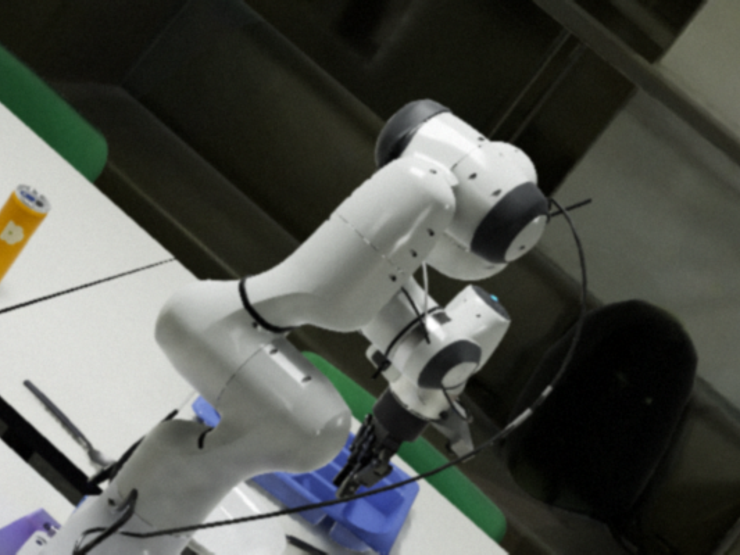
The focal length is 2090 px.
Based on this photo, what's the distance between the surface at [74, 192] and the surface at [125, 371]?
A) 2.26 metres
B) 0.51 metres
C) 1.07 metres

B

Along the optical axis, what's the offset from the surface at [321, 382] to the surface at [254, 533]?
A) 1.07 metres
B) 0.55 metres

B

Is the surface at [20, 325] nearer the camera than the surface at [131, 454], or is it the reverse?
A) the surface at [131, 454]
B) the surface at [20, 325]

A

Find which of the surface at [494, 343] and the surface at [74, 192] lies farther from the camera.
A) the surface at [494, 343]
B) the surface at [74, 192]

B

